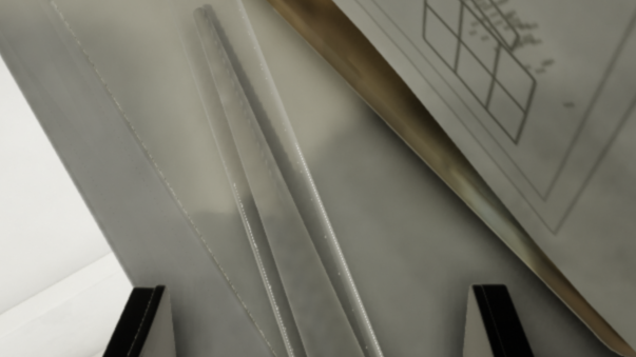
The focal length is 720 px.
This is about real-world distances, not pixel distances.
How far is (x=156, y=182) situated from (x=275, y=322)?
4.5 centimetres

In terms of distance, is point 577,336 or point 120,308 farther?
point 120,308

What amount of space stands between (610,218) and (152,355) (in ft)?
0.28

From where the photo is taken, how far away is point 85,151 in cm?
17.7

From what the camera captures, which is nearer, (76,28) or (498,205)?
(498,205)

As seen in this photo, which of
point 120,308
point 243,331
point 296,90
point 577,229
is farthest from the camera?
point 120,308

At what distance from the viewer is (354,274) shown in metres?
0.17

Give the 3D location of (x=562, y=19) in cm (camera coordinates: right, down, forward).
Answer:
(3.5, -2.3, 10.1)

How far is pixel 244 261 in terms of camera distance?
16.7cm

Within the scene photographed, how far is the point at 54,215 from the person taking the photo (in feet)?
1.56

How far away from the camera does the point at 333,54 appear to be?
0.597 ft

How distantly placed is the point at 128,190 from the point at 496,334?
0.09 metres

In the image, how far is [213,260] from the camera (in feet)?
0.55

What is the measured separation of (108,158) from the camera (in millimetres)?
176

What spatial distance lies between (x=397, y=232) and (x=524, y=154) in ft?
0.15

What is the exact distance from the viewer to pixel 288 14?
0.19m

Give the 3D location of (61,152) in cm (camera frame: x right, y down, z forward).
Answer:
(-6.3, -0.6, 17.7)
